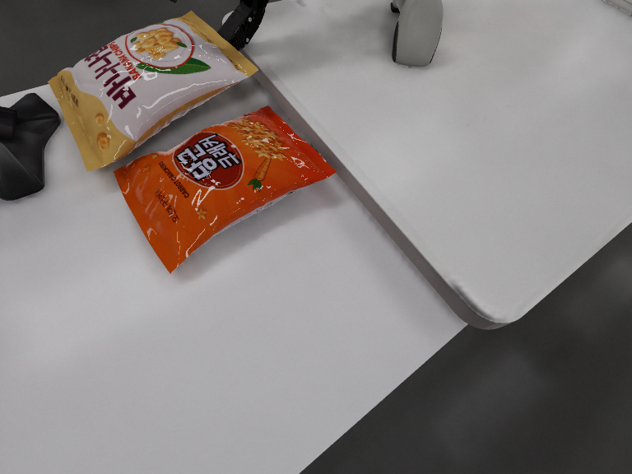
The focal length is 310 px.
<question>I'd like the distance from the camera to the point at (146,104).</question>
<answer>362 millimeters</answer>
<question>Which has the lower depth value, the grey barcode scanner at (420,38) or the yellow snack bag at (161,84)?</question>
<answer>the yellow snack bag</answer>
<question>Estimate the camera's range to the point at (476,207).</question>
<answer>362 millimeters</answer>
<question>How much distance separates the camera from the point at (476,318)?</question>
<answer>303 millimeters</answer>
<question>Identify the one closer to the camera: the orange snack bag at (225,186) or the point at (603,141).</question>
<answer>the orange snack bag at (225,186)</answer>
